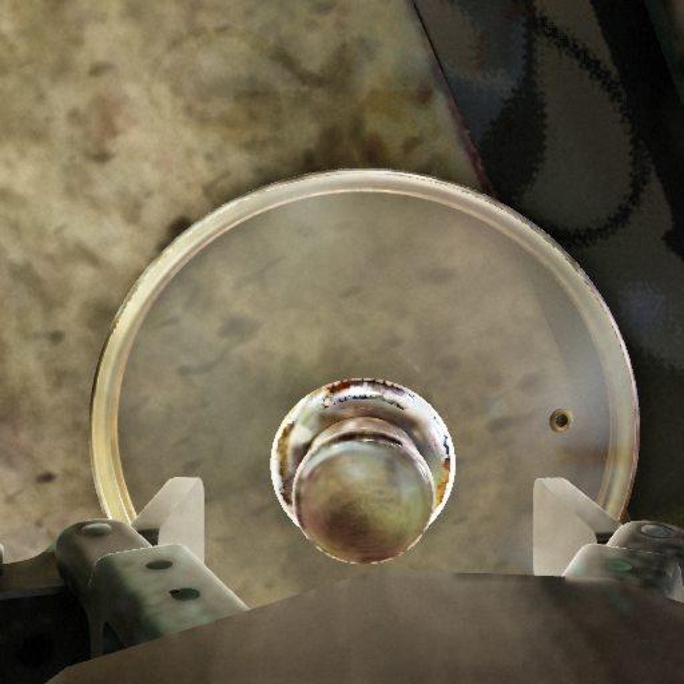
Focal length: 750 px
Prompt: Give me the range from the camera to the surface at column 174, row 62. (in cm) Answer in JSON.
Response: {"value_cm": 24.6}

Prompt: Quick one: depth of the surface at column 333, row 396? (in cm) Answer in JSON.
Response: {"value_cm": 24.0}

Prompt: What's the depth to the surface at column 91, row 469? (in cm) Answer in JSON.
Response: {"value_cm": 27.7}

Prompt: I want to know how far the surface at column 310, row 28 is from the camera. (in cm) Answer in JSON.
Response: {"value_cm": 24.4}

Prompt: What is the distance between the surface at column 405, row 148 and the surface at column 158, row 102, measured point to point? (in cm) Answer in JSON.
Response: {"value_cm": 8.3}

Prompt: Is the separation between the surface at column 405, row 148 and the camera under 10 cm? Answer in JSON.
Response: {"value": false}

